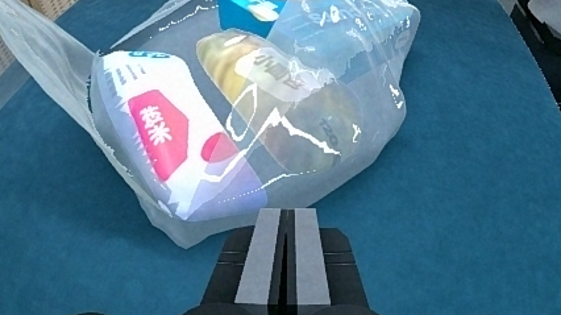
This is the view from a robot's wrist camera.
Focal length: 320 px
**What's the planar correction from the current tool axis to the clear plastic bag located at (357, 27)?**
The move is 49mm to the right and 75mm up.

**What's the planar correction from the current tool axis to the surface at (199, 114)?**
61mm to the left and 14mm up to line up with the surface at (199, 114).

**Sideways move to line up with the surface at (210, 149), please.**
It comes to 49mm to the left.

